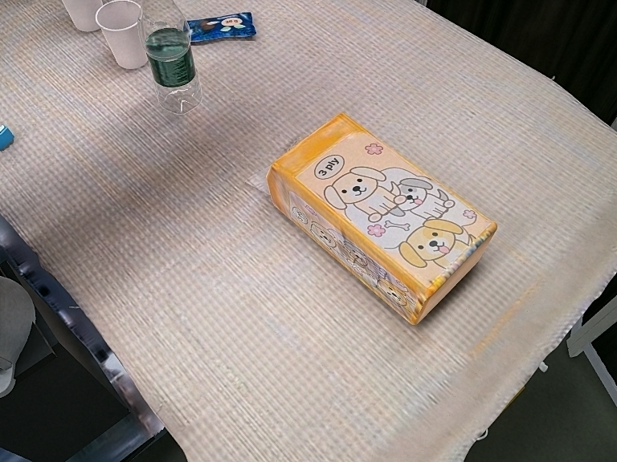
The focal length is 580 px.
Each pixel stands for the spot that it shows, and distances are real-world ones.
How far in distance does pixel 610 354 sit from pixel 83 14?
4.084 feet

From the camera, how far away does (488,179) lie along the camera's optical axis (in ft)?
2.62

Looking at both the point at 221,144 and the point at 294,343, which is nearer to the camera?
the point at 294,343

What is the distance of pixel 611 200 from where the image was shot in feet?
2.57

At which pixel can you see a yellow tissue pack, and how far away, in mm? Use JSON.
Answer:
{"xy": [425, 223], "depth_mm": 653}

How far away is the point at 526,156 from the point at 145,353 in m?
0.57

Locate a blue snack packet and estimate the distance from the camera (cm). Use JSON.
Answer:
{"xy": [243, 27], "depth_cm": 93.1}

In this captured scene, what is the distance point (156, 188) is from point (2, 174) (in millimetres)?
214

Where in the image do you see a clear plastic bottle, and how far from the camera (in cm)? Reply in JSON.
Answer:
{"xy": [172, 50], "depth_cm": 74.4}

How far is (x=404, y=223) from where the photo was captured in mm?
653

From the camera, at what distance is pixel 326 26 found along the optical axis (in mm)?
956

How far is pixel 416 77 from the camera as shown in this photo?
0.90m

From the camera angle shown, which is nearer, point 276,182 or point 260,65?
point 276,182

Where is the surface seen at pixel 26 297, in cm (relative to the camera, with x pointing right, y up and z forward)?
(-33.0, -7.9, 68.0)

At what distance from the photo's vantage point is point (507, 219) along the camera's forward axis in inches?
30.16

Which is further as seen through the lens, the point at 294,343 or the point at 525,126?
the point at 525,126

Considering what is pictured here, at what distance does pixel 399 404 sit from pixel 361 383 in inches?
1.84

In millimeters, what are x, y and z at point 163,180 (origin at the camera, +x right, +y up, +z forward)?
(-198, 70, 792)

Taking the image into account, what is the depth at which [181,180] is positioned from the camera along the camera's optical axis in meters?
0.79

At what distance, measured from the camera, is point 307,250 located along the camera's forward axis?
73.8cm
